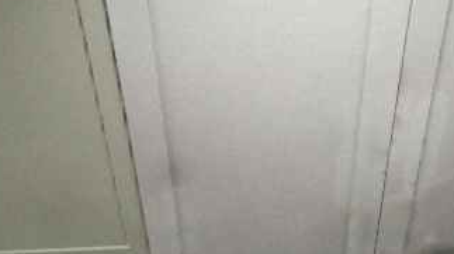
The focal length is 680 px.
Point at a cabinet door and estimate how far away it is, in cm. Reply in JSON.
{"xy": [291, 216], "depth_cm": 131.0}
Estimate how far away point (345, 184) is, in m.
1.265
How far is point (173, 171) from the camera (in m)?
1.209
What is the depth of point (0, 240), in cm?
129.7
